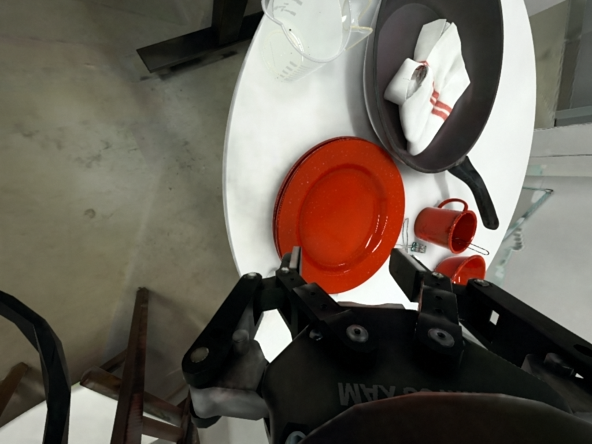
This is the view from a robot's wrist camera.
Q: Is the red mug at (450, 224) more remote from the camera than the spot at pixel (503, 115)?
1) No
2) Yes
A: 1)
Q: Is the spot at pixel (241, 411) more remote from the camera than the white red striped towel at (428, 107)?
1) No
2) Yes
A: 1)
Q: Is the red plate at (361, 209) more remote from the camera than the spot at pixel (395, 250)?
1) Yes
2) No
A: 1)
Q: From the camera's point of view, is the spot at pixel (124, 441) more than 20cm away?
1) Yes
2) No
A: 1)
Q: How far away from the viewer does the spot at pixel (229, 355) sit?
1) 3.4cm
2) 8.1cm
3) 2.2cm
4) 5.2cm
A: 2)
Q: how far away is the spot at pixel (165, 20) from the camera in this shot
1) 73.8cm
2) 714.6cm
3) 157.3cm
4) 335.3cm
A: 1)
